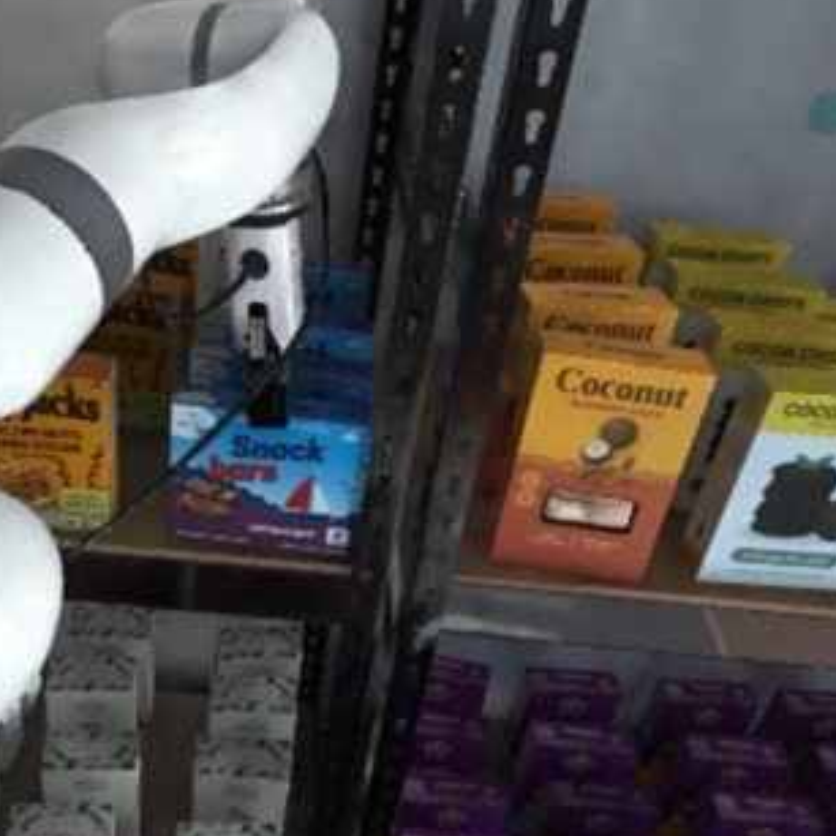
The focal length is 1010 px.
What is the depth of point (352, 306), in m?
1.083
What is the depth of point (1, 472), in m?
0.856
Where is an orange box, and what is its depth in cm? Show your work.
Position in the image: (575, 477)
Endpoints: (572, 571), (629, 340)
Size in pixels = sqrt((629 - 572)^2 + (571 - 340)^2) = 238 px
Real size: about 21.1 cm
Depth = focal length * real size / size in pixels = 1010 * 21.1 / 238 = 89.5 cm
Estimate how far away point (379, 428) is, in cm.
80.3
